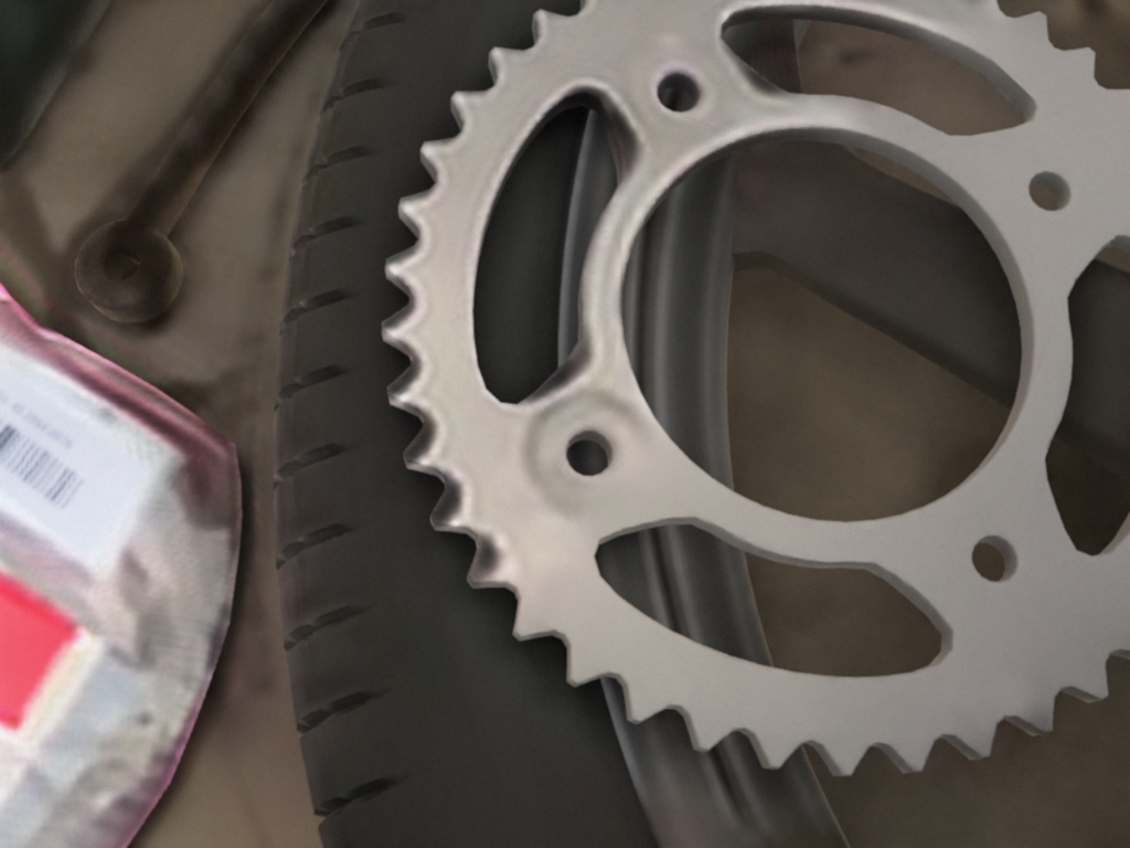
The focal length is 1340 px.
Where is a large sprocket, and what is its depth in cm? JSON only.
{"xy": [1046, 652], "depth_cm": 23.7}
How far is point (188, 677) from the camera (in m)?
0.311
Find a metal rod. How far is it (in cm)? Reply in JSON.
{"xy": [118, 240], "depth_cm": 34.3}
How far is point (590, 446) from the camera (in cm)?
25.4
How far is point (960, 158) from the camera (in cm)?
26.3
